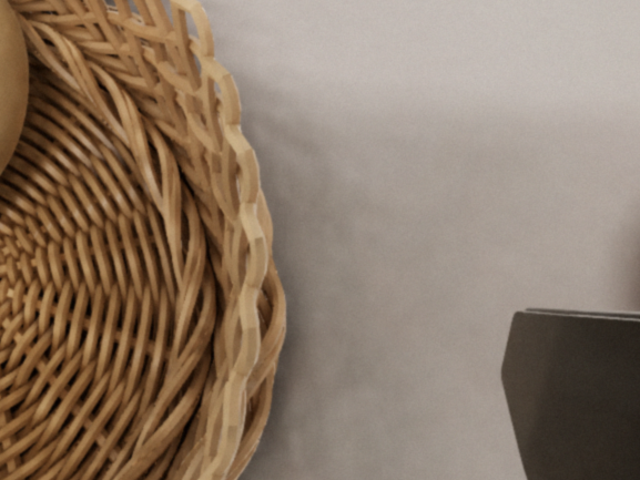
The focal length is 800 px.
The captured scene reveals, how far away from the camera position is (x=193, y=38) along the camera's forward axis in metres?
0.167

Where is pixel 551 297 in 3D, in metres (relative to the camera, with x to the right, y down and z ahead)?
(0.059, 0.015, 0.202)

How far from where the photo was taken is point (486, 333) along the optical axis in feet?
0.663

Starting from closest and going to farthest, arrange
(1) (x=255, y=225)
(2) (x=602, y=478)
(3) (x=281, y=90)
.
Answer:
(2) (x=602, y=478) → (1) (x=255, y=225) → (3) (x=281, y=90)

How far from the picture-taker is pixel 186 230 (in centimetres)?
20.2

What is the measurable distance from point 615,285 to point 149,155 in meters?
0.122

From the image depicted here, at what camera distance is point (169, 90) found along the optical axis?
192mm

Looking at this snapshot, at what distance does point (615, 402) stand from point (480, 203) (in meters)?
0.145

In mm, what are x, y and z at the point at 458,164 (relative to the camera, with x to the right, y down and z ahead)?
(37, -20, 211)

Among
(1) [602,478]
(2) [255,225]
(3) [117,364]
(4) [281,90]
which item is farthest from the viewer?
(4) [281,90]

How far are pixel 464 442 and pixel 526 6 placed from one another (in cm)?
11.8

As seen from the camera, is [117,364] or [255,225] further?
[117,364]

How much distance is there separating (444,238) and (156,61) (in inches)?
3.32

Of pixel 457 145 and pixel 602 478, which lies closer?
pixel 602 478

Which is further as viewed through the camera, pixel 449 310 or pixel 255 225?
pixel 449 310

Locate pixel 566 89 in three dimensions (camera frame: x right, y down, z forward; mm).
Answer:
(65, -40, 213)

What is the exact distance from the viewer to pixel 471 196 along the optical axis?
20.9cm

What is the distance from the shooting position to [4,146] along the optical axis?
18.6 centimetres

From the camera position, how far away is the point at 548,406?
0.083 meters

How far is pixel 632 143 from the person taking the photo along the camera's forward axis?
0.209 meters

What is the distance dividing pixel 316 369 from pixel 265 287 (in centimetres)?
2.6

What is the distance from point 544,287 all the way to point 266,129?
0.276ft

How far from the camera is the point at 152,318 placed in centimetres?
20.7
